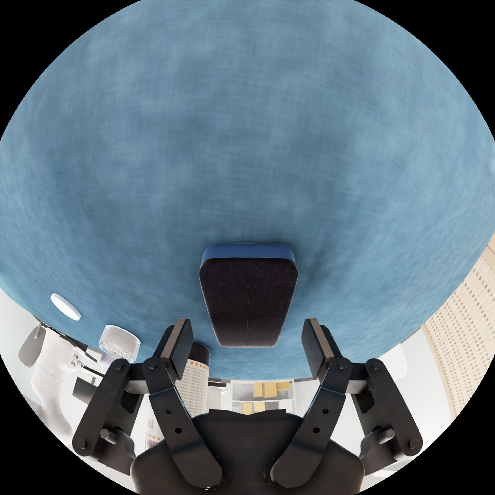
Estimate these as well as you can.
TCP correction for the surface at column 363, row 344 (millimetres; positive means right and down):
+187, +131
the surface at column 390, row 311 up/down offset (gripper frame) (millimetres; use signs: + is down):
+35
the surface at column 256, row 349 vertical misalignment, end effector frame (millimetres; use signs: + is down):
+95
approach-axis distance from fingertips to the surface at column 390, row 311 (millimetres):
40
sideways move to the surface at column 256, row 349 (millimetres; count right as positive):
+11
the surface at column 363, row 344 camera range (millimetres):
231
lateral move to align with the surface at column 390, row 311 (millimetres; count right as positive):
+171
